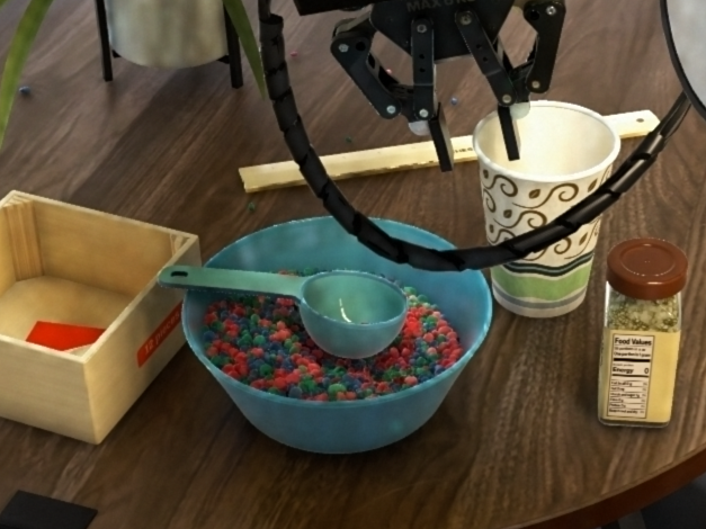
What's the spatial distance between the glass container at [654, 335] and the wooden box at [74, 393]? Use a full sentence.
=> The real-world distance between the glass container at [654, 335] and the wooden box at [74, 393] is approximately 323 millimeters.
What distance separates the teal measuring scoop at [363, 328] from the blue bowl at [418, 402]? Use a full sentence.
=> A straight line from the teal measuring scoop at [363, 328] to the blue bowl at [418, 402] would be 54 millimeters long.
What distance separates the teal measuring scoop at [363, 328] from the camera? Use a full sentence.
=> Seen from the camera, the teal measuring scoop at [363, 328] lies at a depth of 939 millimeters.
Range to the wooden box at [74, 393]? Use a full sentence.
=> In camera coordinates, the wooden box at [74, 393] has a depth of 952 millimeters.
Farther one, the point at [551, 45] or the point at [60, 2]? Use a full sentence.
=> When the point at [551, 45] and the point at [60, 2] are compared by camera distance, the farther is the point at [60, 2].
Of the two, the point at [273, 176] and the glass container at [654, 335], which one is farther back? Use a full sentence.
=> When the point at [273, 176] and the glass container at [654, 335] are compared by camera distance, the farther is the point at [273, 176].
